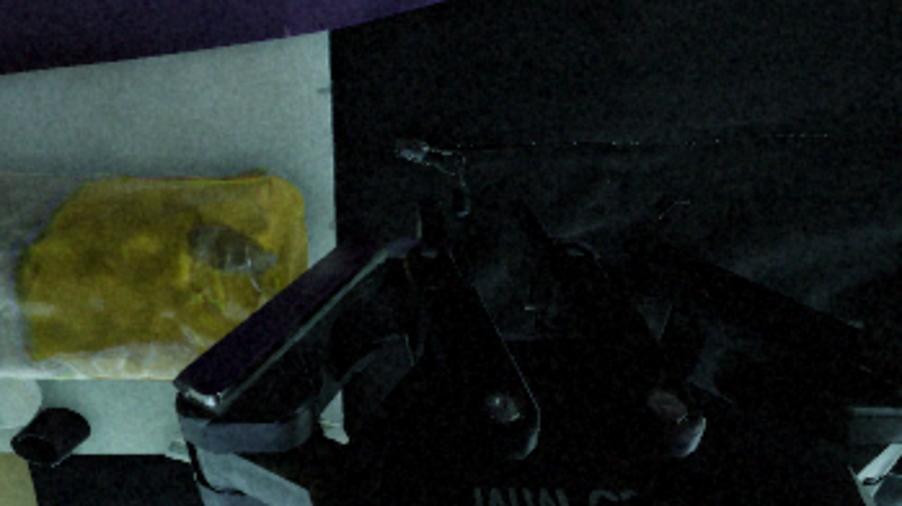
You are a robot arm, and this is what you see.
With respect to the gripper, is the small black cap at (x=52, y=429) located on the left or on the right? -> Left
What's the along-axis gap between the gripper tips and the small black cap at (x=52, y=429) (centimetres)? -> Roughly 2.0 centimetres
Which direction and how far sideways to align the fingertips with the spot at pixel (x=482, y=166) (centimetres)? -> 1.3 centimetres to the right
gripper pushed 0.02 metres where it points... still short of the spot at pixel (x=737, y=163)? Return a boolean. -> True
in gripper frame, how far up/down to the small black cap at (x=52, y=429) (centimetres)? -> 12.1 centimetres down
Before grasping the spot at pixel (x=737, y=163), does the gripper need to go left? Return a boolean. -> False
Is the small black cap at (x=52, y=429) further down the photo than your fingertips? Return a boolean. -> True
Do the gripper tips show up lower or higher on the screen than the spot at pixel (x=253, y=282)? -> Higher
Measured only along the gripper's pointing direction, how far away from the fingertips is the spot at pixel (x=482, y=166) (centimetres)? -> Roughly 4.3 centimetres
